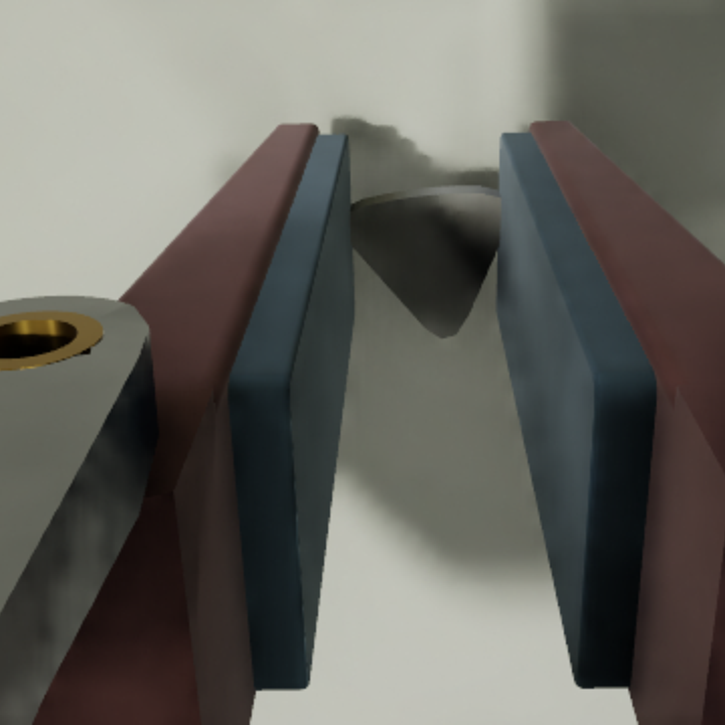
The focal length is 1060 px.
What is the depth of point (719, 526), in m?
0.041
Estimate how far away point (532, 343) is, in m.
0.079
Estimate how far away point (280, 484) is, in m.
0.054
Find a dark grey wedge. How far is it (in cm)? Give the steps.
Location: (423, 240)
Endpoints: (425, 187), (425, 328)
Span in the image = 328 - 187 = 141 px
True span ~ 1.5 cm
Distance from the camera = focal length * true span / span in the image = 1060 * 1.5 / 141 = 11.3 cm
